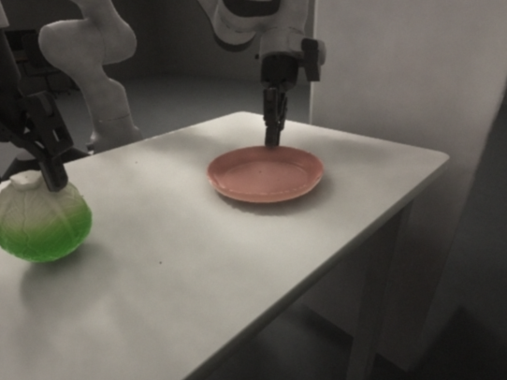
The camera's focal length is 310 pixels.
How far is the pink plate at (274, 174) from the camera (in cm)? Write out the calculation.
Real span ≈ 19.6 cm
Opposite edges: (206, 173), (322, 173)
Apparent span = 322 - 206 = 116 px
Distance from the camera = focal length × real span / apparent span = 310 × 19.6 / 116 = 52.4 cm
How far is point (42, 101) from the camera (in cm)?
29.2
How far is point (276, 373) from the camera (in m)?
0.99
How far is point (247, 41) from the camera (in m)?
0.67
